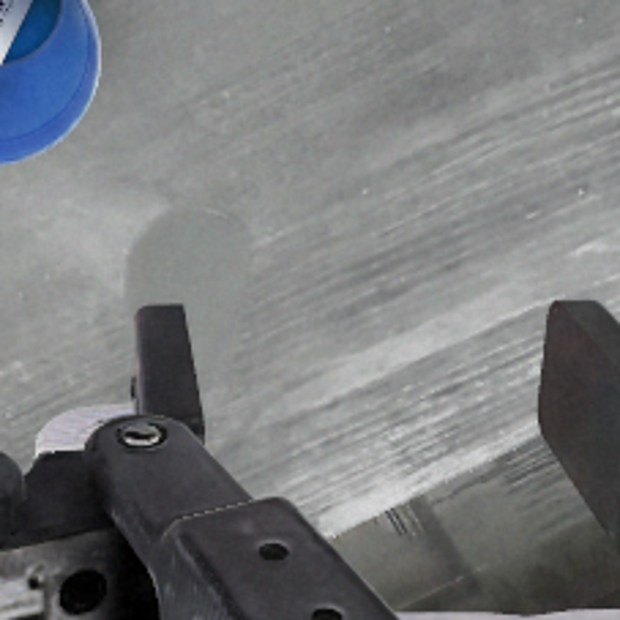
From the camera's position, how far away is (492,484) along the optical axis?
5.202 feet

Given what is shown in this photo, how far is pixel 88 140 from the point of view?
17.88 inches

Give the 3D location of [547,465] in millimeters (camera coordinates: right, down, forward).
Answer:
(312, 204, 1587)

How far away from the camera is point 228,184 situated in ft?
1.56

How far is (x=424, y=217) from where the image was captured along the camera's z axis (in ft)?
1.65

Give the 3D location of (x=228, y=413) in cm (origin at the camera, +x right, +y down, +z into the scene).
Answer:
(-3.8, 4.7, 52.9)

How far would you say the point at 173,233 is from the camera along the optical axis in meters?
0.48

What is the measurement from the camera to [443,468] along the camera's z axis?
0.57m

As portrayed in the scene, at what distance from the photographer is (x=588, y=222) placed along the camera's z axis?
1.702 feet

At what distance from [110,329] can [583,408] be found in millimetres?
357

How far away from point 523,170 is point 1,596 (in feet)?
1.36

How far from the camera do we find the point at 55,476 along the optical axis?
0.410 ft

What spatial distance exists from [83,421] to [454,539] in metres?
1.53

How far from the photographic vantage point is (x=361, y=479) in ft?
1.84

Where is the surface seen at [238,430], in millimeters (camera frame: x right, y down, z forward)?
(-33, 55, 535)

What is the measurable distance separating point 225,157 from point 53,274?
8.9cm
